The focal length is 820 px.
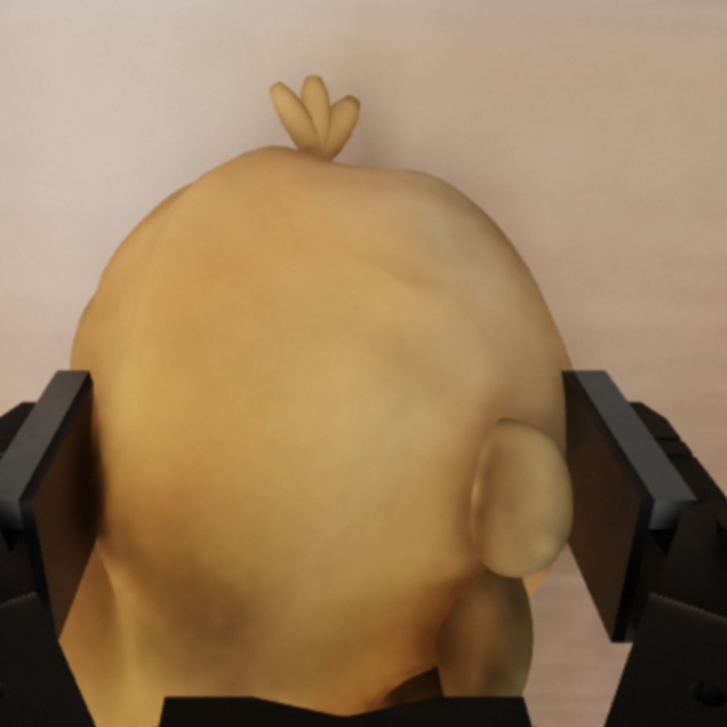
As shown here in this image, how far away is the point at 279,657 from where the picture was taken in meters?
0.11

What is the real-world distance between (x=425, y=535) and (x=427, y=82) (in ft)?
0.40

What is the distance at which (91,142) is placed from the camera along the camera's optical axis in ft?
0.63

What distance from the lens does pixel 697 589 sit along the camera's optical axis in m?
0.08

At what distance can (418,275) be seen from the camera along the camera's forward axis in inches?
4.35

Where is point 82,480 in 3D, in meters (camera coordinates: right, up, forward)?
(-0.040, -0.017, 0.113)

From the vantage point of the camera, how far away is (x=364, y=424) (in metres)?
0.10

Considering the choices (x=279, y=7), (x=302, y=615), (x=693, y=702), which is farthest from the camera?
(x=279, y=7)

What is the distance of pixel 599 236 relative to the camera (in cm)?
21.0

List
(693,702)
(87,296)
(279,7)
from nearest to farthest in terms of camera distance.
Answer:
(693,702), (279,7), (87,296)

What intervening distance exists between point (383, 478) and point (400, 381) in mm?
12

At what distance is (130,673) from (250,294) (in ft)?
0.20

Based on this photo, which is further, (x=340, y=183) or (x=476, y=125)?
(x=476, y=125)

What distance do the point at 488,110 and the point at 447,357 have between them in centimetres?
10.6

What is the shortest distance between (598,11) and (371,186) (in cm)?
9.7

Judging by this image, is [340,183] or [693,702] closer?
[693,702]

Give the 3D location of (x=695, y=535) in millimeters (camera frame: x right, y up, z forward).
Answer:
(35, -18, 90)

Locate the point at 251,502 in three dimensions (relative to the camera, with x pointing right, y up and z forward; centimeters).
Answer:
(-1.4, -1.8, 10.3)

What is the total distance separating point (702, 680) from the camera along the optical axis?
0.07 m

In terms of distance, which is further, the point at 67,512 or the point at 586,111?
the point at 586,111

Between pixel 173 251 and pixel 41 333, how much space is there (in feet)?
0.40

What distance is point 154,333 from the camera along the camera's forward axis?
10.5 centimetres

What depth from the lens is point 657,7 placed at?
0.615 ft
